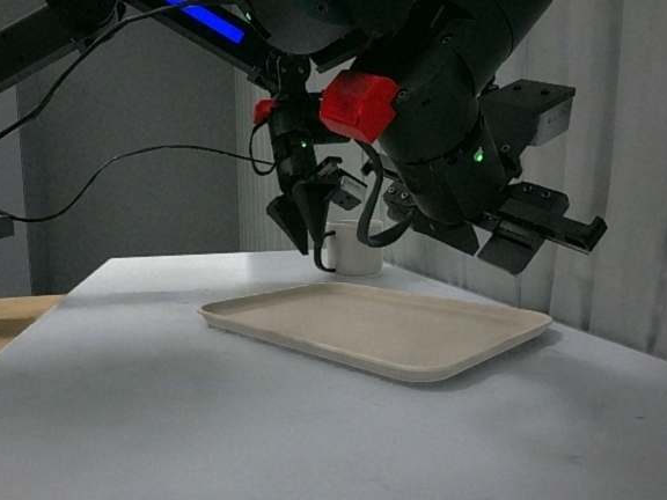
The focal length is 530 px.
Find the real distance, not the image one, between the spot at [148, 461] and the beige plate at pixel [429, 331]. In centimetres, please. 29.8 cm
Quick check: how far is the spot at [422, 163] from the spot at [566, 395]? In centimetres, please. 18.5 cm
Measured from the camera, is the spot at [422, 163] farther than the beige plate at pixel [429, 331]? No
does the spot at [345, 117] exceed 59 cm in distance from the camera No
